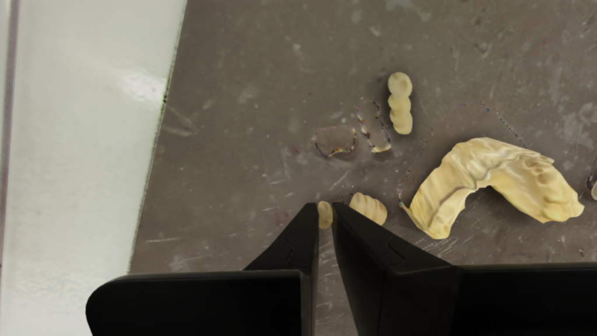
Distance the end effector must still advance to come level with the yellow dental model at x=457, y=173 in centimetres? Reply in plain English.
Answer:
2 cm in the pointing direction.
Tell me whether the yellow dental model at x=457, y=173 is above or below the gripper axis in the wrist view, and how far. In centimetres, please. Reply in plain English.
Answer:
That's 1 cm up, gripper frame.
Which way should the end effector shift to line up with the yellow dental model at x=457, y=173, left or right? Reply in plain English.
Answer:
My answer: right.
